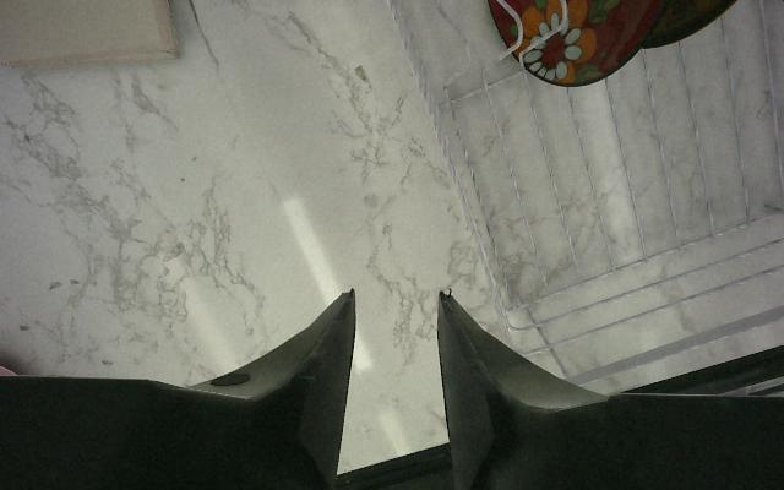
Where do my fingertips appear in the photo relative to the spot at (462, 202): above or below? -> Below
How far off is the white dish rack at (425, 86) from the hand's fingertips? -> Approx. 157 mm
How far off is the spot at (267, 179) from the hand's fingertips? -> Approx. 244 mm
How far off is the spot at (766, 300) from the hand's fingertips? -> Approx. 438 mm
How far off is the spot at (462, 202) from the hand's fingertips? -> Approx. 107 mm
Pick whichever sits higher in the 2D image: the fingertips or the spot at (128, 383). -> The fingertips
